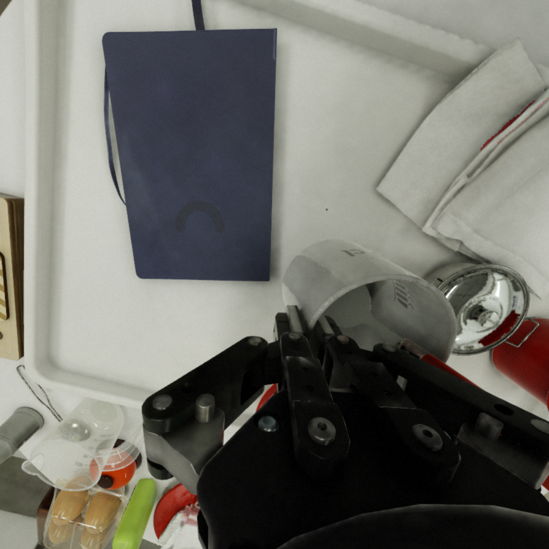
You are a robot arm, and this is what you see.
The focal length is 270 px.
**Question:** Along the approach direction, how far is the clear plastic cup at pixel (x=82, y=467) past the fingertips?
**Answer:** Approx. 91 mm.

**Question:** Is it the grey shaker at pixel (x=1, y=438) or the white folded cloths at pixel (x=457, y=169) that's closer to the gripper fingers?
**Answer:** The white folded cloths.

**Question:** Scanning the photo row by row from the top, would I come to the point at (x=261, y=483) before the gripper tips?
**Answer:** No.

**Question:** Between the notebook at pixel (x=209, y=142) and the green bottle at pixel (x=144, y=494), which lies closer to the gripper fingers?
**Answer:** The notebook.

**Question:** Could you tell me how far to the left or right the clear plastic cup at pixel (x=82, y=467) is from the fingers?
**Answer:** Left: 248 mm.

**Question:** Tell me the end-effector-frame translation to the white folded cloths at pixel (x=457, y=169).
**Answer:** Right: 168 mm, up: 94 mm, forward: 142 mm.

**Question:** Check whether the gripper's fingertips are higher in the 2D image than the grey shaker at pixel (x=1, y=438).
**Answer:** Yes.

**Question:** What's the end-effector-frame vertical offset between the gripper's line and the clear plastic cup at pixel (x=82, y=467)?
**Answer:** Down: 260 mm.

